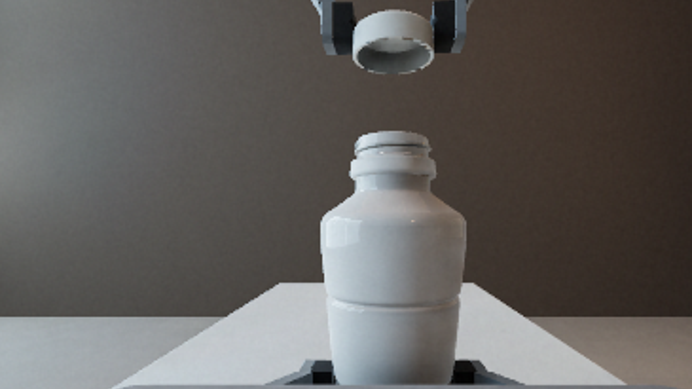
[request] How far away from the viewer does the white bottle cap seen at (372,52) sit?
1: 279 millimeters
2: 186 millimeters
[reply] 2
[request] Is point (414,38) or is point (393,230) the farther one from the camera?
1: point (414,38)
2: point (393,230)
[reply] 1
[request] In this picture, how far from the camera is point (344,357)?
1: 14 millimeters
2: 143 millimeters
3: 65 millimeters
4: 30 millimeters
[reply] 2
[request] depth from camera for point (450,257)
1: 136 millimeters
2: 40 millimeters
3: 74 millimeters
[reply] 1
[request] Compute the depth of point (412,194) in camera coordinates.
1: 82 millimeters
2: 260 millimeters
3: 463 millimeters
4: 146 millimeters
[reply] 4
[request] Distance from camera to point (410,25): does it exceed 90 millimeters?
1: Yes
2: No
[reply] 1
